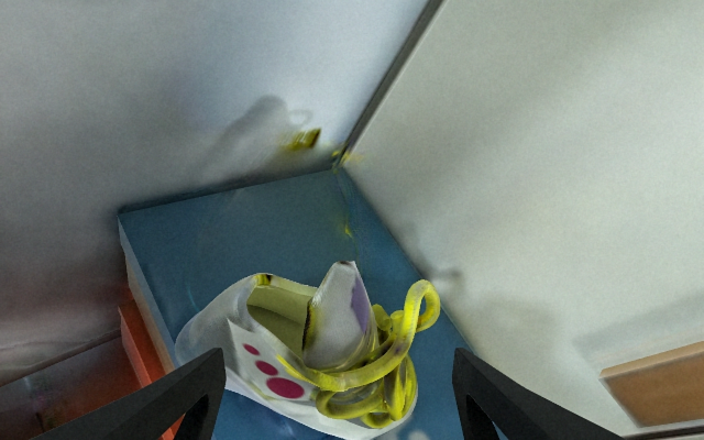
### Along the viewing direction, how far away is pixel (x=249, y=219)? Reply in plain English.
I'd estimate 30.9cm.

### Is pixel (x=482, y=362) more remote from the camera than pixel (x=227, y=248)? (Y/N)
N

### Need depth of pixel (x=161, y=226) from the camera. Reply in plain English.
About 27.2cm from the camera.

### farther from camera: pixel (x=365, y=202) or pixel (x=190, y=333)? Reply in plain English.
I'd go with pixel (x=365, y=202).

### I'm wondering how far pixel (x=365, y=202) is from pixel (x=161, y=226). Reply in plain English.
My estimate is 19.4cm.

